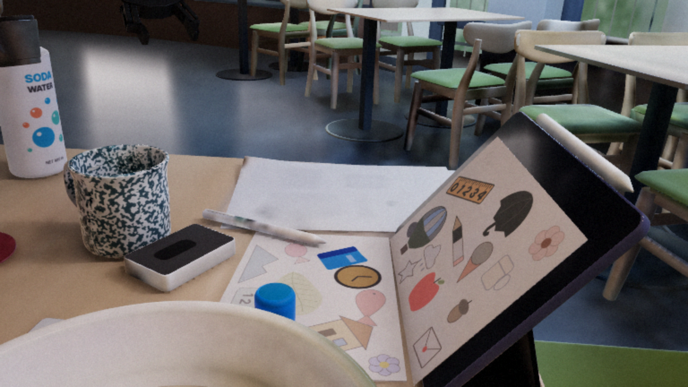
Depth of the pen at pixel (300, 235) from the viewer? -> The pen at pixel (300, 235) sits about 56.5 cm away.
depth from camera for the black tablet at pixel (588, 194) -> It's 37.1 cm away.
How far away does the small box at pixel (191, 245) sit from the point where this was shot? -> Estimated at 52.5 cm.
